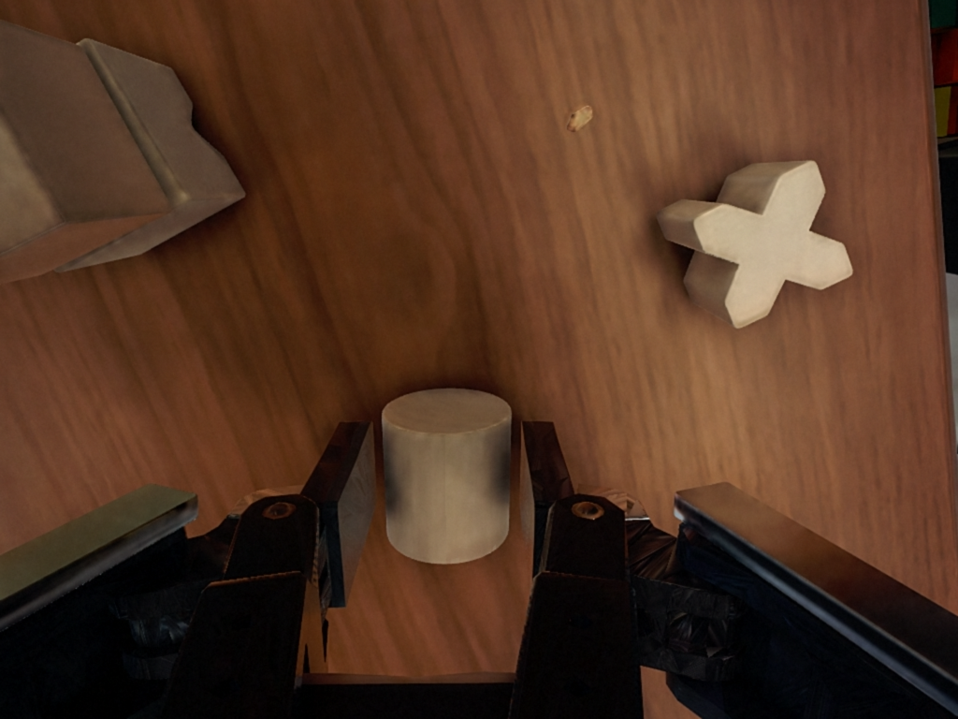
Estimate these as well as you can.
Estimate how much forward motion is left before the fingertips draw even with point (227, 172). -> About 0.8 centimetres along the axis.
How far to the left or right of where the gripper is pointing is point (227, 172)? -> Approximately 4.6 centimetres to the left.
